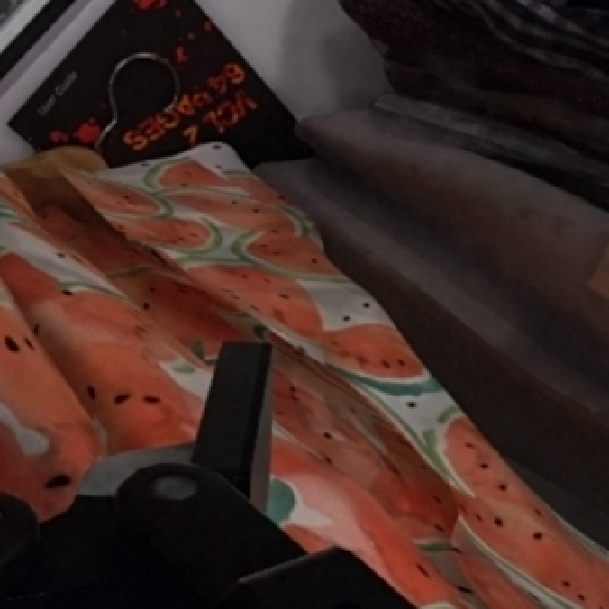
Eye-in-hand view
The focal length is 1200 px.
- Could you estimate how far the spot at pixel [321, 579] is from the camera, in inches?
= 3.9
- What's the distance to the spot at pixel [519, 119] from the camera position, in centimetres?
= 73.3
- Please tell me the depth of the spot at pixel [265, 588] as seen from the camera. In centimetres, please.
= 9.7
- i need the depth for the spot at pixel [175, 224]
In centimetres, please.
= 69.7
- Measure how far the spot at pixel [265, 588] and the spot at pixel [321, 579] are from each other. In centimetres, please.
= 0.5
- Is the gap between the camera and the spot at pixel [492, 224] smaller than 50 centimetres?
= nope
